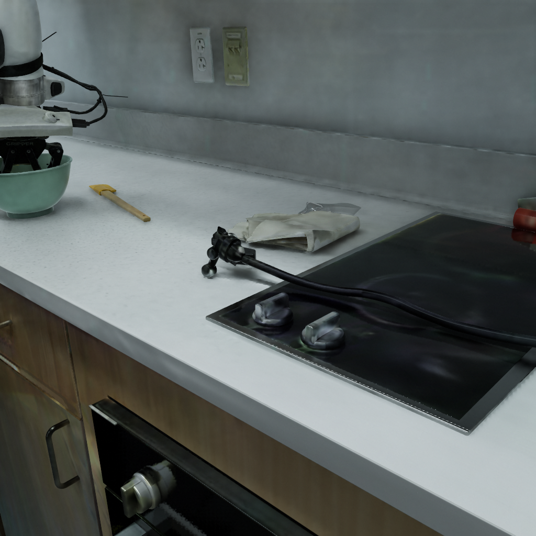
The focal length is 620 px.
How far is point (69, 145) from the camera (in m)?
1.713
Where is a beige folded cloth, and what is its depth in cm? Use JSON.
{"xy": [270, 231], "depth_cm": 86.5}
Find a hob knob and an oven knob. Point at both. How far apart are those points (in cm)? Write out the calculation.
Hob knob: pixel (280, 315), depth ≈ 64.0 cm
Oven knob: pixel (135, 498), depth ≈ 68.8 cm
Offset across the image ≈ 26.3 cm
Depth offset = 68.8 - 64.0 = 4.8 cm
Total distance = sqrt(offset across the image^2 + depth offset^2) = sqrt(26.3^2 + 4.8^2) = 26.7 cm
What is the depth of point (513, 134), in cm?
94.1
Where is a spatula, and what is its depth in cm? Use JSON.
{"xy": [104, 189], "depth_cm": 118.3}
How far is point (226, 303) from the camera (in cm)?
70.5
